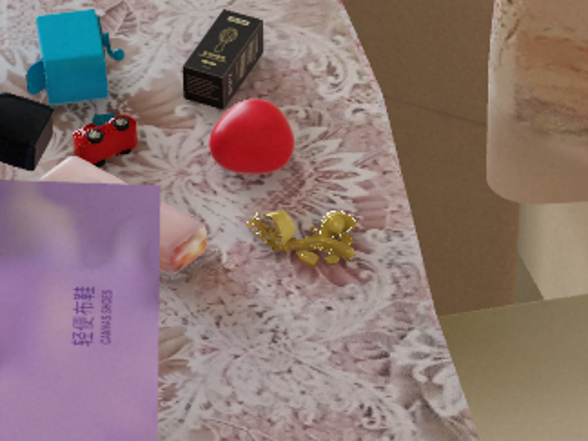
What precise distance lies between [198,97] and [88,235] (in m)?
0.483

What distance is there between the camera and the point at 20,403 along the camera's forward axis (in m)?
2.185

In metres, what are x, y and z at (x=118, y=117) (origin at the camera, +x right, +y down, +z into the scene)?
(-0.148, -0.087, 2.732)

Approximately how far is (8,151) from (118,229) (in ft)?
0.485

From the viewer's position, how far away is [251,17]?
281.2cm

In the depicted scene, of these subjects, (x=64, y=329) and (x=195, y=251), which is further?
(x=195, y=251)

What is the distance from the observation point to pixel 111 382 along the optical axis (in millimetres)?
2209

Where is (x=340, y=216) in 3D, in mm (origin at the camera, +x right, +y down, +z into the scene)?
(38, -3, 2652)

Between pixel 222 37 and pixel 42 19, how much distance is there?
15.6 cm

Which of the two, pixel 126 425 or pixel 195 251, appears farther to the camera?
pixel 195 251

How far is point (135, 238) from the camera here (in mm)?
2317

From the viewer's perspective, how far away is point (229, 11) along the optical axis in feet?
9.245

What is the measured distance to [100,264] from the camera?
7.531ft

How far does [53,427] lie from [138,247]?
7.47 inches

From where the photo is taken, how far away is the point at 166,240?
8.563ft

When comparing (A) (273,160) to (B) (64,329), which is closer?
(B) (64,329)

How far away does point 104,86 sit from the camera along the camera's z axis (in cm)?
277.2
